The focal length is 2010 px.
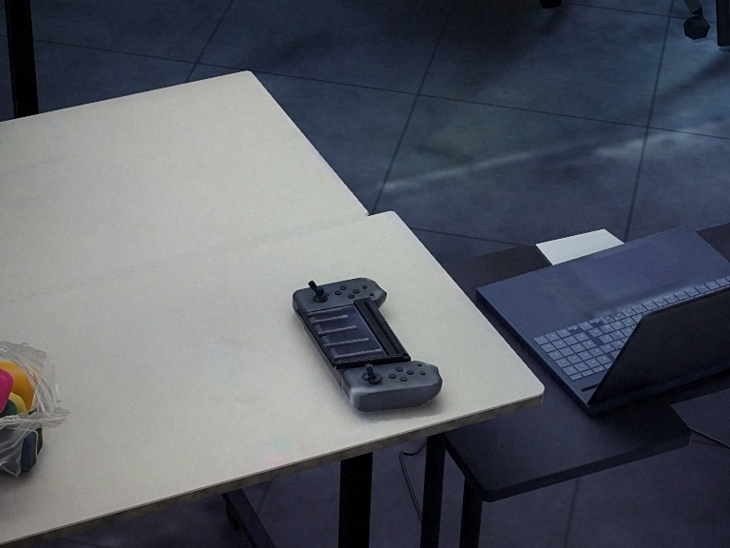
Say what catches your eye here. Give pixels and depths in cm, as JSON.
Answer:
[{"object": "open laptop", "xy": [679, 311], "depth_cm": 242.6}, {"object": "dark handheld controller", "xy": [347, 324], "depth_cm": 241.2}]

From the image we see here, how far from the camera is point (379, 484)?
3.373 metres

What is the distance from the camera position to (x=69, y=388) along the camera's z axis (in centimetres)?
234.8

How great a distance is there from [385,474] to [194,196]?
882 millimetres

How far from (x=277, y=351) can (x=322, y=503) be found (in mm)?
961

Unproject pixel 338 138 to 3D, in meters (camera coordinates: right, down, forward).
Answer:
(-0.055, -0.285, 4.239)

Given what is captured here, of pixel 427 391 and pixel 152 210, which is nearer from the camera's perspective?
pixel 427 391

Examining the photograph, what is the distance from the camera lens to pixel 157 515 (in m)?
3.297

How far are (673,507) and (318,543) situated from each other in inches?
23.54

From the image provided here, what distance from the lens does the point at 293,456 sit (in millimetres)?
2264

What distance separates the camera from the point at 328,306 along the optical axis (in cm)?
243.8

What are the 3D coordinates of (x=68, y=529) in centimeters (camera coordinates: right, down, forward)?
(-31.9, 27.5, 217.0)

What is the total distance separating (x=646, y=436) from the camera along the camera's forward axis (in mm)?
2553

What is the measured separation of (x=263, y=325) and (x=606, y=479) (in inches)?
44.15

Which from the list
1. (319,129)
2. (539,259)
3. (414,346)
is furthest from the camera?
(319,129)

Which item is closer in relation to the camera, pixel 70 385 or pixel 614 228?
pixel 70 385

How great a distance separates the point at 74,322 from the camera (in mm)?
2448

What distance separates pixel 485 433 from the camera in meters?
2.548
